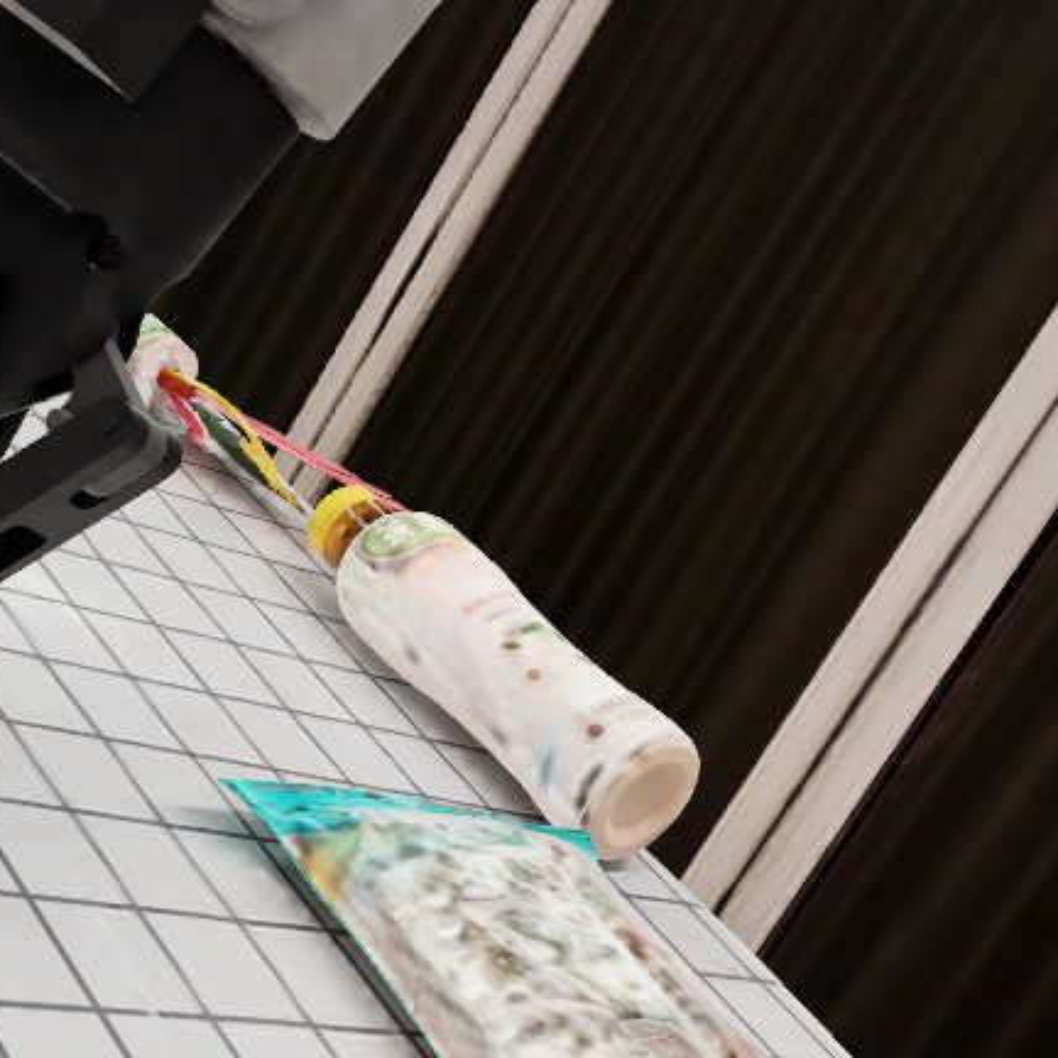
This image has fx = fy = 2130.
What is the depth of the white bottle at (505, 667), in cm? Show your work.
Physical size ≈ 5.5 cm
Edge pixels: (458, 721), (546, 622)
Size in the image = sqrt((546 - 458)^2 + (721 - 622)^2) = 132 px
Distance = focal length * physical size / size in the image = 2130 * 5.5 / 132 = 88.8 cm
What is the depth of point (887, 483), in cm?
125.8
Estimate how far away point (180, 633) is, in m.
0.827
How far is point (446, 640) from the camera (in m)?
0.874
